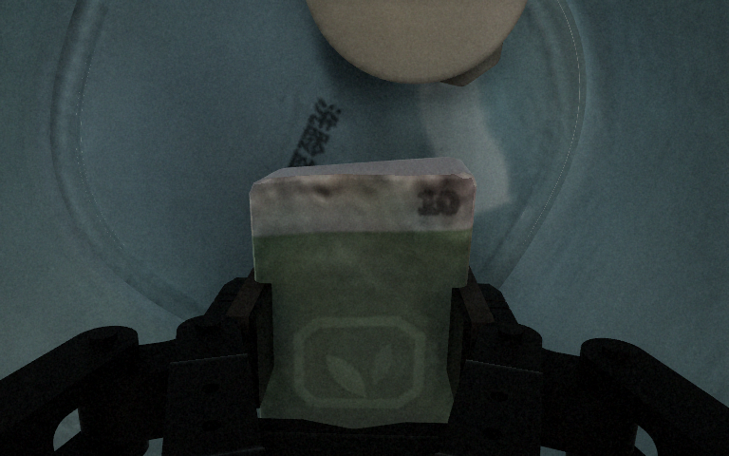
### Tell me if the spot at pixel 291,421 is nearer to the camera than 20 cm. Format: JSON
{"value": true}

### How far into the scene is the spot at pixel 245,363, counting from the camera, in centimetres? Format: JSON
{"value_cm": 9.1}

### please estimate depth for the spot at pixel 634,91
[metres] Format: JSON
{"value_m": 0.167}

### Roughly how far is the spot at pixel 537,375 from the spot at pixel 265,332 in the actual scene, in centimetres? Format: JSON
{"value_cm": 6.5}

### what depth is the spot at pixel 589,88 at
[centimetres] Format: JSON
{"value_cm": 18.2}

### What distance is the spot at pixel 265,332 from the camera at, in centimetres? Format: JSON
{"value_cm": 13.1}

